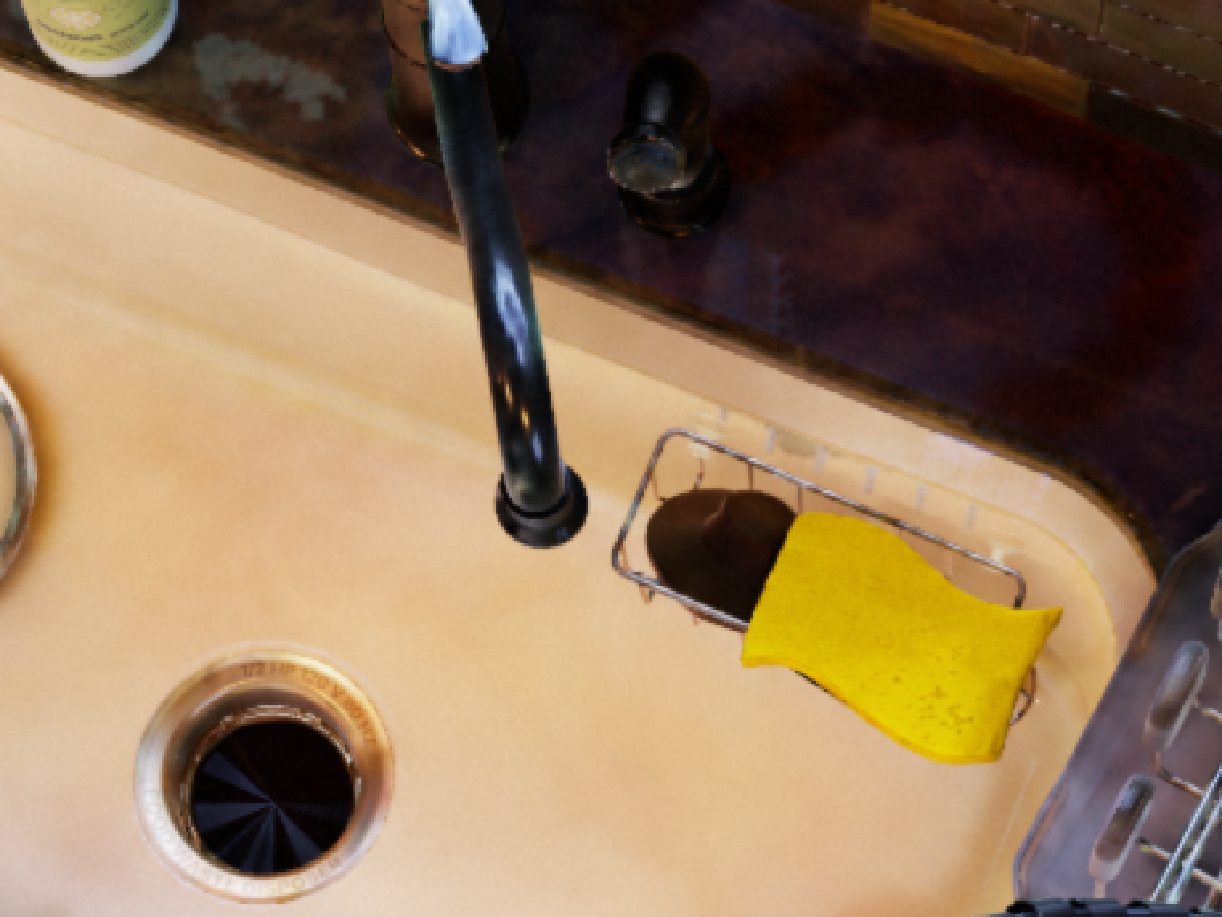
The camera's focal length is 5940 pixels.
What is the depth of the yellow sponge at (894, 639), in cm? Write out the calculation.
True span ≈ 11.6 cm
Opposite edges: (766, 582), (1019, 694)
Apparent span = √((1019 − 766)² + (694 − 582)²) = 277 px
Depth = focal length × true span ÷ apparent span = 5940 × 11.6 ÷ 277 = 248.8 cm
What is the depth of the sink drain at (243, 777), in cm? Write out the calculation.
True span ≈ 11.4 cm
Opposite edges: (135, 777), (391, 777)
Apparent span = 391 − 135 = 256 px
Depth = focal length × true span ÷ apparent span = 5940 × 11.4 ÷ 256 = 264.5 cm
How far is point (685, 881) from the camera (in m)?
2.620
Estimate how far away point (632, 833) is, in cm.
262.7
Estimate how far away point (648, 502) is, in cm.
264.5
